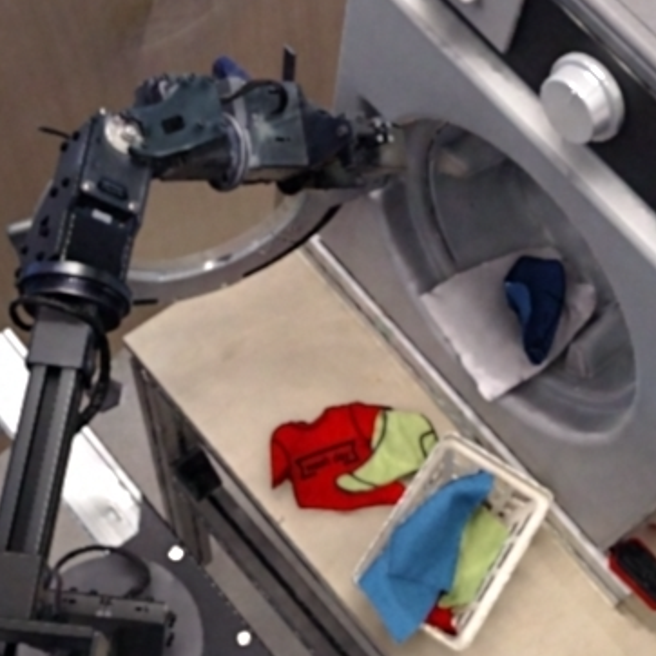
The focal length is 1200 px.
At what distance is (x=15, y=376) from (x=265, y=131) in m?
0.384

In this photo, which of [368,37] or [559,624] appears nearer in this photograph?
[368,37]

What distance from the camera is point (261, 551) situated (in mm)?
1229

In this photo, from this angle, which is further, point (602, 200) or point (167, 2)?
point (167, 2)

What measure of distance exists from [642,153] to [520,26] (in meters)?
0.099

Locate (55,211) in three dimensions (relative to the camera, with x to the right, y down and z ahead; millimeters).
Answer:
(-121, -52, 540)

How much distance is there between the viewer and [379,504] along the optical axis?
0.969 meters

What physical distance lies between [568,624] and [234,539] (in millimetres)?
411

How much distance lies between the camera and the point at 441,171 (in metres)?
0.896

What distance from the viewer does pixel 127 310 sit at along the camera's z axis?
0.536 metres

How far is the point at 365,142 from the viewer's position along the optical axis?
2.005 feet

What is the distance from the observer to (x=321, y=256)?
1.028 meters

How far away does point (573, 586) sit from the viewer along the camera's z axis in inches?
37.56

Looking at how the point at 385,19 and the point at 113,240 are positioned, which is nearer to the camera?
the point at 113,240

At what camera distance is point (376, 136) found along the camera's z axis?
0.604 metres

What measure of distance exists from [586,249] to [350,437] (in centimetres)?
24.6

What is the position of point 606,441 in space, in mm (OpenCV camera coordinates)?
(193, 78, 819)
